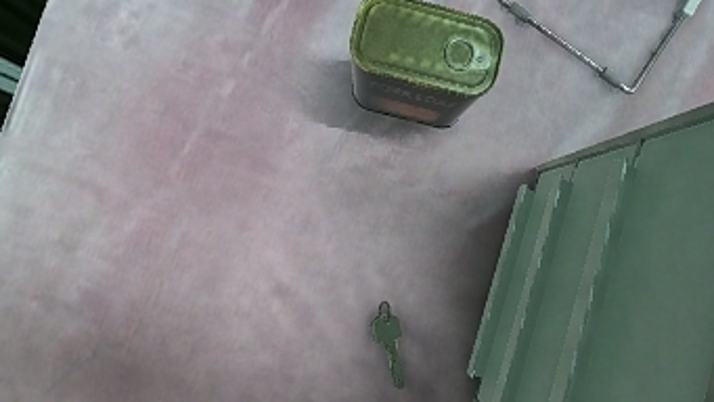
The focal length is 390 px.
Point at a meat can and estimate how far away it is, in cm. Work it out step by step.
Position in the image: (400, 57)
Opposite edges: (349, 43), (495, 83)
Span in the image = √((495 − 349)² + (83 − 43)²) = 151 px
Real span ≈ 9.7 cm
Depth = focal length × real span / span in the image = 390 × 9.7 / 151 = 25.1 cm
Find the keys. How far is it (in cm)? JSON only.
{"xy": [388, 327], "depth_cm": 30.7}
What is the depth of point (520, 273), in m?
0.31
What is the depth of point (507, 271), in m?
0.32
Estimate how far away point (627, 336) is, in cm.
18.1
